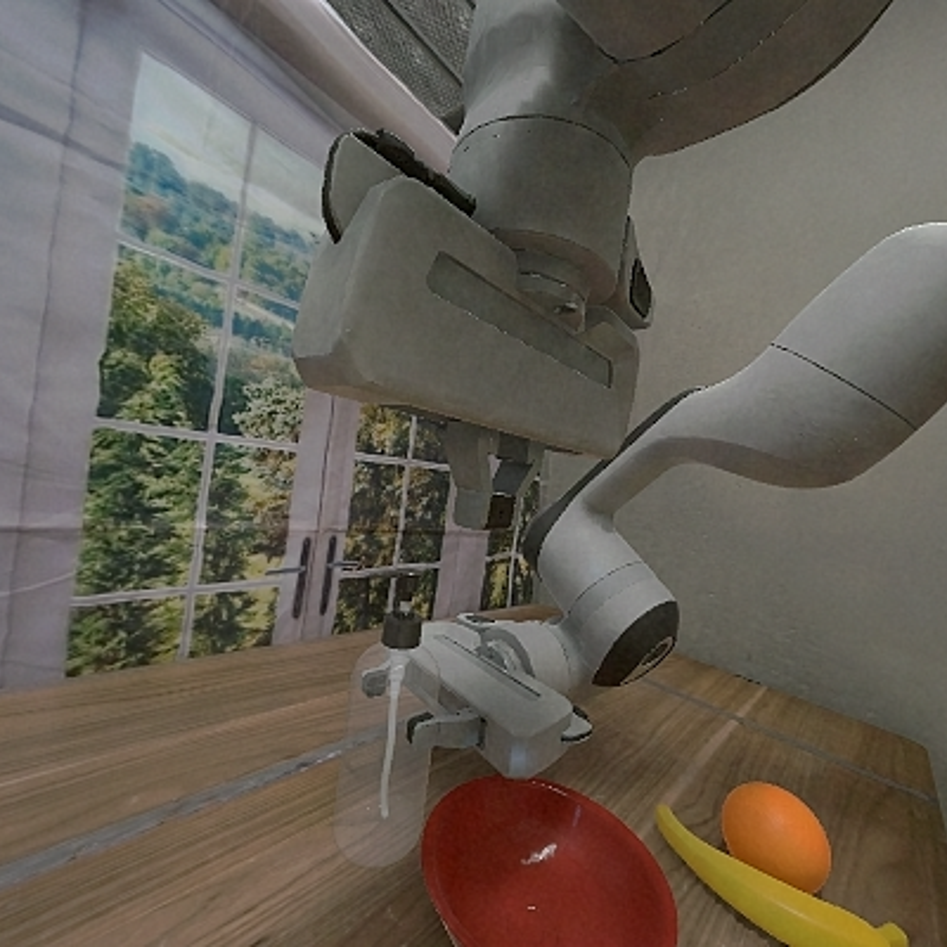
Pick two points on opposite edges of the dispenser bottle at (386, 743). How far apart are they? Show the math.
True span ≈ 21.0 cm
Opposite edges: (371, 868), (409, 568)
Apparent span = √((409 − 371)² + (868 − 568)²) = 302 px
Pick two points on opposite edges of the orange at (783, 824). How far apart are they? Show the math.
True span ≈ 6.5 cm
Opposite edges: (760, 871), (797, 797)
Apparent span = √((797 − 760)² + (871 − 797)²) = 83 px
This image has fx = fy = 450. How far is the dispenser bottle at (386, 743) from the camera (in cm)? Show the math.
Distance = focal length × true span ÷ apparent span = 450 × 21.0 ÷ 302 = 31.3 cm
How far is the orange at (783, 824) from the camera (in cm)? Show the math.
Distance = focal length × true span ÷ apparent span = 450 × 6.5 ÷ 83 = 35.2 cm
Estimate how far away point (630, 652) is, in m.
0.394
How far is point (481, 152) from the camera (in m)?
0.184
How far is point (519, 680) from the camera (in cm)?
38.1
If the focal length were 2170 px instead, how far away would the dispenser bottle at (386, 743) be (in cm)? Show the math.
Distance = focal length × true span ÷ apparent span = 2170 × 21.0 ÷ 302 = 150.9 cm
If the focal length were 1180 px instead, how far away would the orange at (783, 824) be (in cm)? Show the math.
Distance = focal length × true span ÷ apparent span = 1180 × 6.5 ÷ 83 = 92.4 cm
